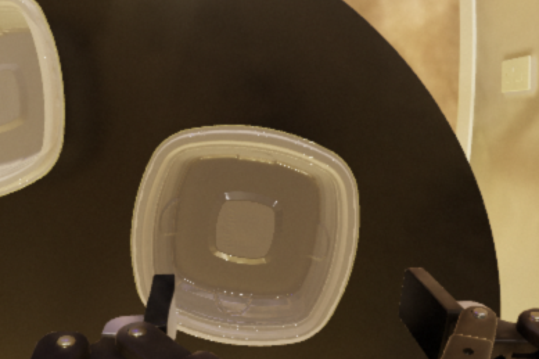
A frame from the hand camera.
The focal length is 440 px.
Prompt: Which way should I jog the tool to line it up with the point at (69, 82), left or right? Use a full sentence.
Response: Relative to the end effector, the point at (69, 82) falls on the left.

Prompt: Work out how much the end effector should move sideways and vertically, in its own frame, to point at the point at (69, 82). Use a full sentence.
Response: The gripper should go 0.157 metres to the left and 0.082 metres up.

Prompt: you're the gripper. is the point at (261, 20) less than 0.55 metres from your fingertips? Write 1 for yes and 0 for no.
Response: 1

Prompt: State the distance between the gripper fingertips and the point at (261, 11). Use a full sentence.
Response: The point at (261, 11) is located 0.267 metres from the end effector's fingertips.

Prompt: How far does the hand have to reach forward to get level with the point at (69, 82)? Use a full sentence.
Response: For the fingertips to be even with the point at (69, 82), the arm must advance 0.239 metres.

